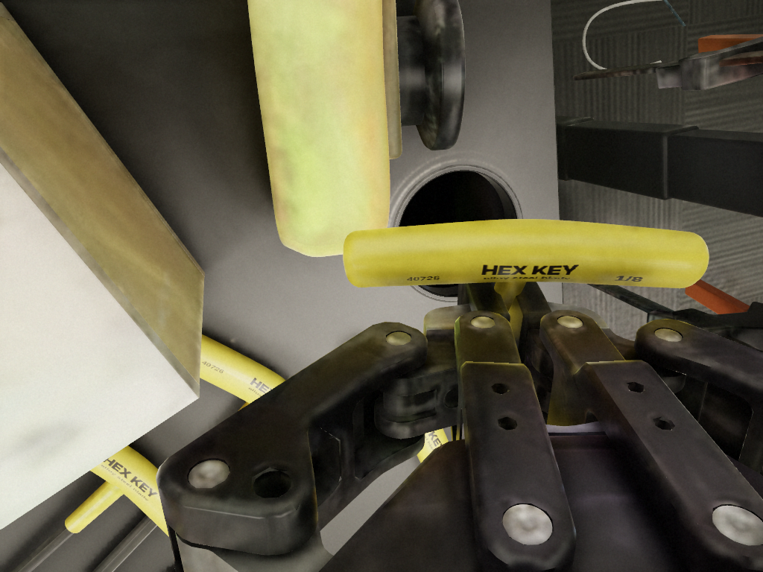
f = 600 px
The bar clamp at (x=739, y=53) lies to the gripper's right.
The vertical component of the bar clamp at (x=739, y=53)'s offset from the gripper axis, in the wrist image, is 4 cm up.
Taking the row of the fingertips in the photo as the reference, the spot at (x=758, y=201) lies above it.
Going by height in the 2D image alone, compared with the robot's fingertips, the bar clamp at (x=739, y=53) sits higher.
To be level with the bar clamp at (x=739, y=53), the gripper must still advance 25 cm.
